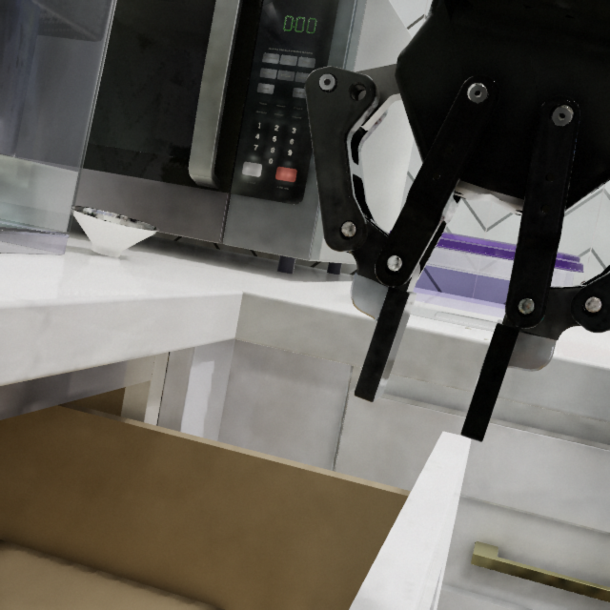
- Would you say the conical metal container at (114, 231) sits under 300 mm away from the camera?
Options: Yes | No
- No
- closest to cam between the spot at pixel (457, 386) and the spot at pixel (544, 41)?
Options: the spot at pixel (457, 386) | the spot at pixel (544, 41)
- the spot at pixel (544, 41)
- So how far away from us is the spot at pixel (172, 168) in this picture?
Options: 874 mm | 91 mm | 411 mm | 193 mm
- 874 mm
